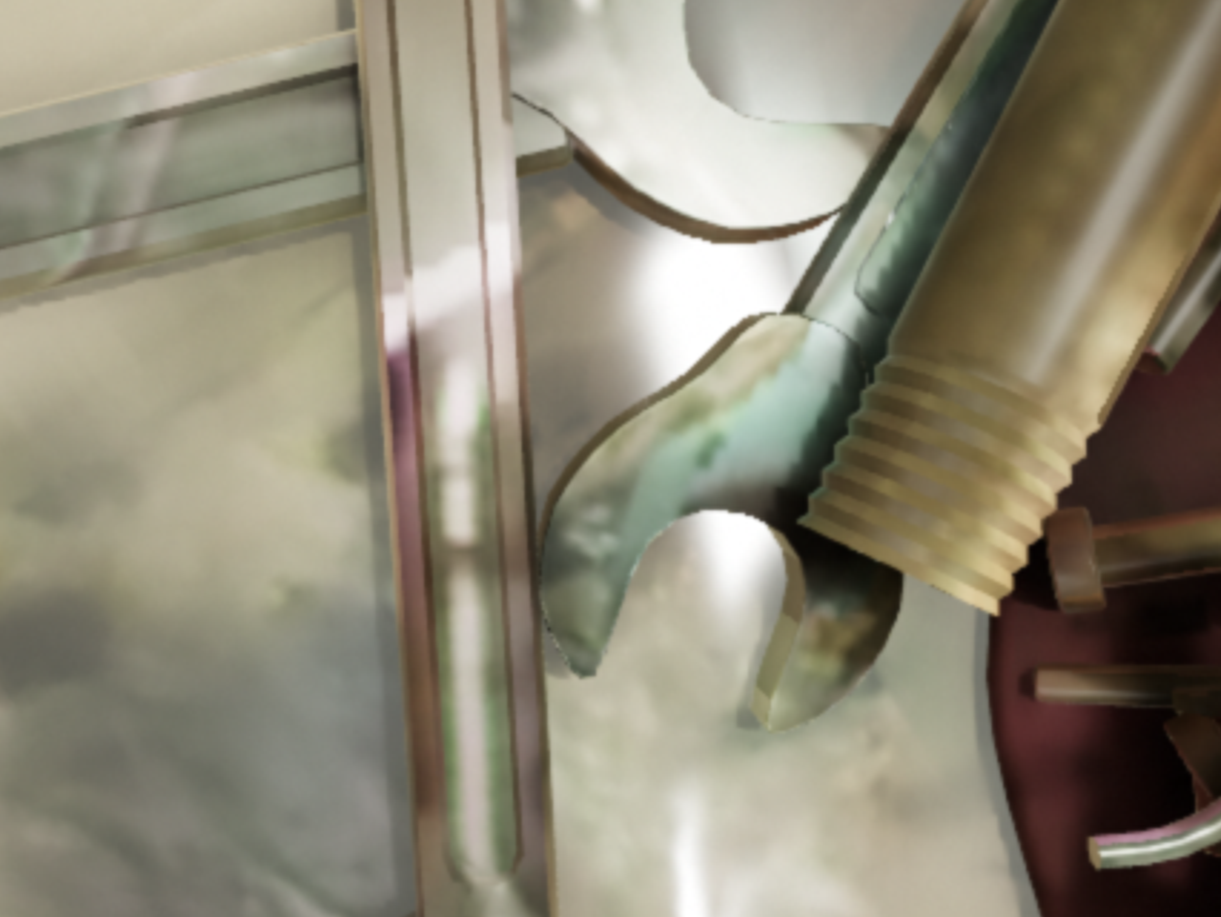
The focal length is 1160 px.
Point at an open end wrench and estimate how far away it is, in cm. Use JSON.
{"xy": [144, 187], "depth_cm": 9.6}
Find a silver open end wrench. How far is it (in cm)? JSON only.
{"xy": [445, 136], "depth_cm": 9.1}
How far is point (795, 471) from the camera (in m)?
0.096
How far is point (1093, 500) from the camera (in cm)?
9.9
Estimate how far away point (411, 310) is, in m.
0.092
